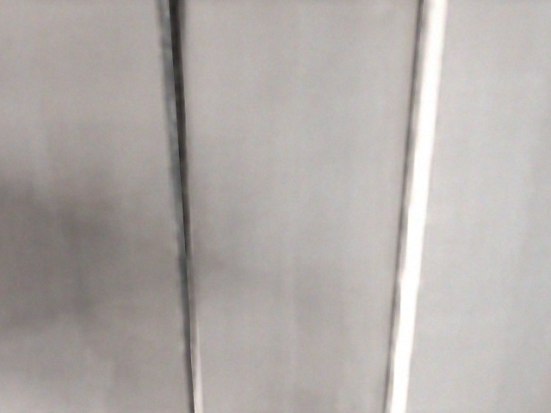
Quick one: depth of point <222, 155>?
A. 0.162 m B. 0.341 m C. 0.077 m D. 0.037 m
C
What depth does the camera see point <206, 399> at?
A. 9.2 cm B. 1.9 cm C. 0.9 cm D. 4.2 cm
A
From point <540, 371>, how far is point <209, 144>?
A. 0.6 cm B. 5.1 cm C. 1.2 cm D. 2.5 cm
B
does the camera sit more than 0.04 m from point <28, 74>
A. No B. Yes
B
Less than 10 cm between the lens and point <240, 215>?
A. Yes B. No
A
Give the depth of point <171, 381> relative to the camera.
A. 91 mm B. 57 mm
A
